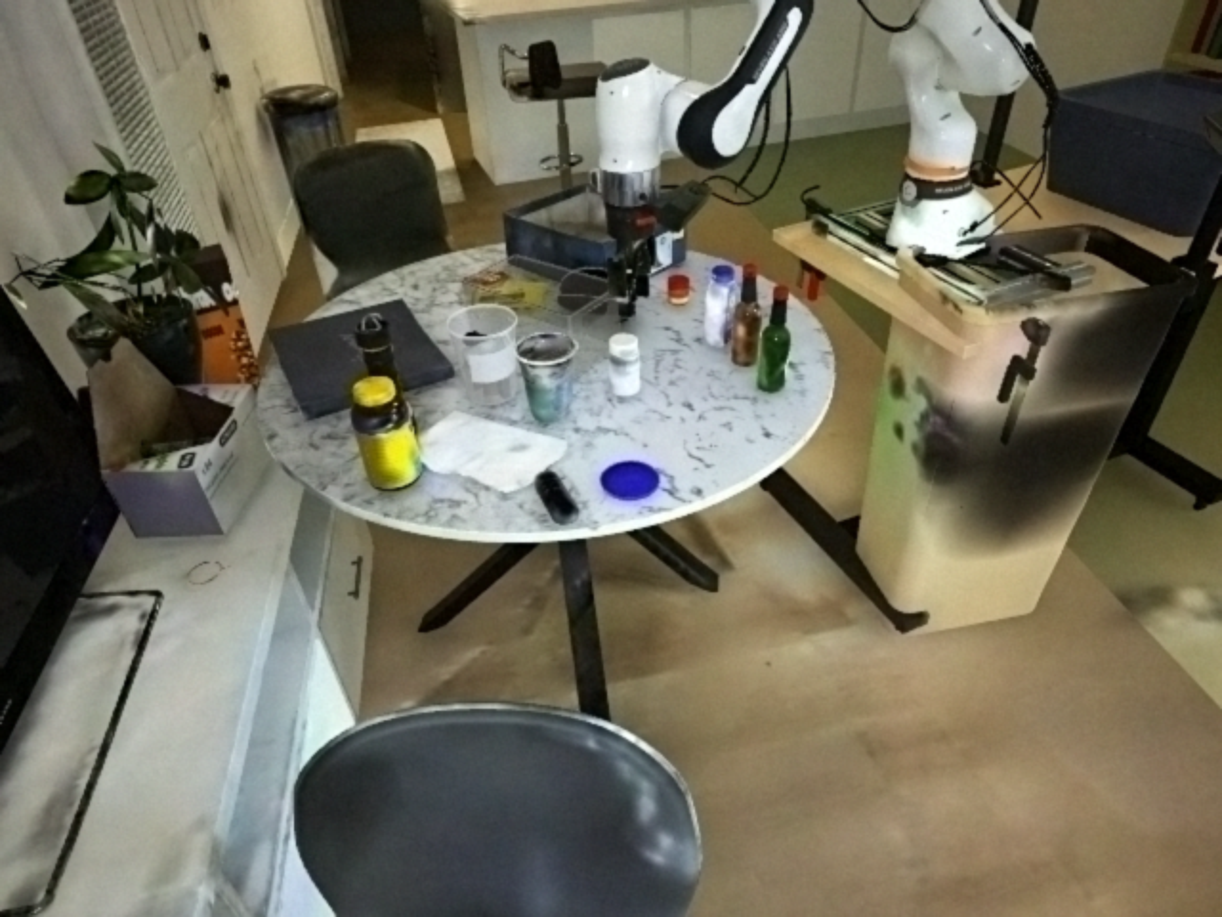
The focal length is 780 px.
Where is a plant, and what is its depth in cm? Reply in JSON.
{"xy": [184, 358], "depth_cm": 140.6}
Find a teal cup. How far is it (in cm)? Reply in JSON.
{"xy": [548, 384], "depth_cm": 121.7}
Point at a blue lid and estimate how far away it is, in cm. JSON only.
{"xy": [636, 486], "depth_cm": 113.8}
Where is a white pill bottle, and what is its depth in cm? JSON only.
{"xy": [631, 379], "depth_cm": 131.2}
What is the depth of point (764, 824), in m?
1.478
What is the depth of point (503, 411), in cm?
130.8
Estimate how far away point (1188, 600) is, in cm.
186.4
